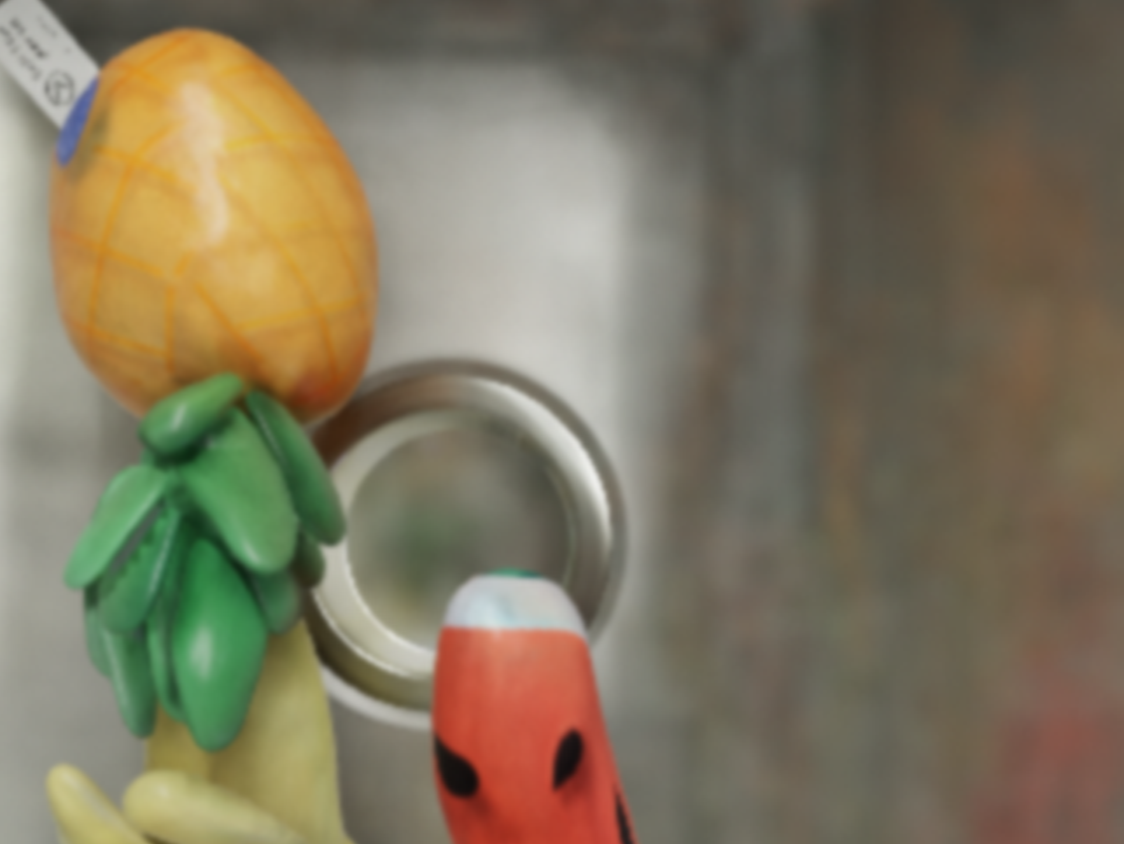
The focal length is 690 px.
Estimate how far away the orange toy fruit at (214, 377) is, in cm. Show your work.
Actual span: about 14.0 cm
Edge pixels: (158, 35), (262, 664)
Span in pixels = sqrt((262 - 158)^2 + (664 - 35)^2) = 638 px
Distance = focal length * actual span / span in pixels = 690 * 14.0 / 638 = 15.1 cm
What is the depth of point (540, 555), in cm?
26.3
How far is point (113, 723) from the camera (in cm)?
22.2
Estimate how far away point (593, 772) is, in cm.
12.8
